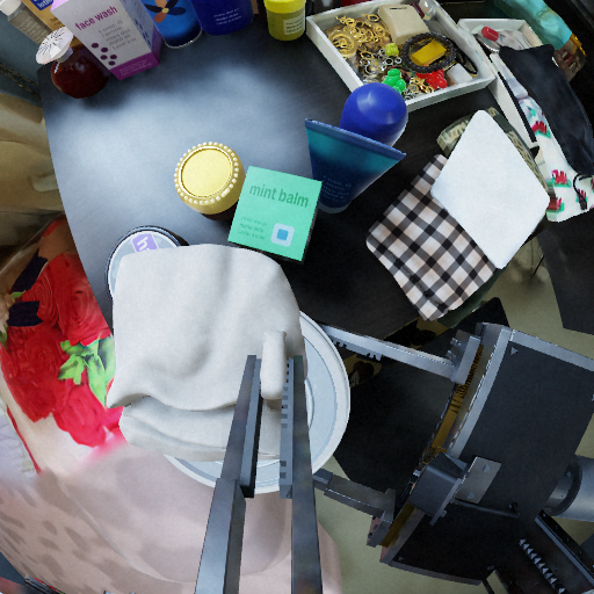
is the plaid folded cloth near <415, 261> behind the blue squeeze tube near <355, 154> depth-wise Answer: yes
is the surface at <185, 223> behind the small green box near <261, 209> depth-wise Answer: yes
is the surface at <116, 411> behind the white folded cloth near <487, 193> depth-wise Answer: yes
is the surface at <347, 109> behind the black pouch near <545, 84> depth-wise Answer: no
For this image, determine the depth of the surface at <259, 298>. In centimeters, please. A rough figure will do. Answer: I'd say 13 cm.
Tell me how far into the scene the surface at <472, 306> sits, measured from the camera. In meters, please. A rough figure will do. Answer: Roughly 0.26 m from the viewpoint.
